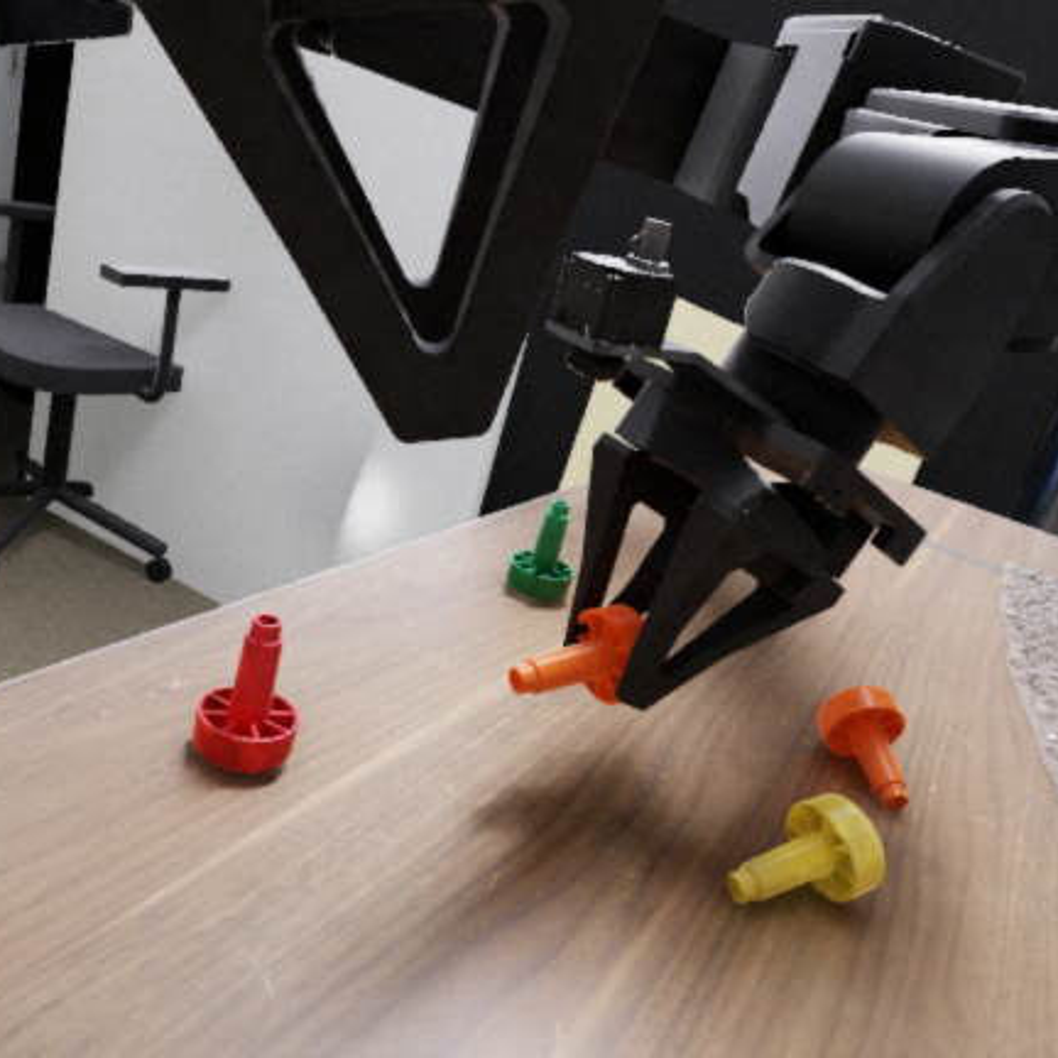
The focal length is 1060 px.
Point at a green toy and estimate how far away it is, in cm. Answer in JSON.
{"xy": [547, 579], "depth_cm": 52.7}
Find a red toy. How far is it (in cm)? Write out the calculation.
Location: (253, 716)
Opposite edges: (246, 631), (246, 771)
Size in the image = 771 - 631 = 140 px
True size: about 4.5 cm
Depth = focal length * true size / size in the image = 1060 * 4.5 / 140 = 34.1 cm
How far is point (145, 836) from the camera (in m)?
0.30
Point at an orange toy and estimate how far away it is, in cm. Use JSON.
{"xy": [603, 645], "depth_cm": 36.2}
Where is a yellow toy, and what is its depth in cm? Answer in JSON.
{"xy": [855, 860], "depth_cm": 33.8}
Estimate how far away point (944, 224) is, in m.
0.31
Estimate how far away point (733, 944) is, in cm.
32.4
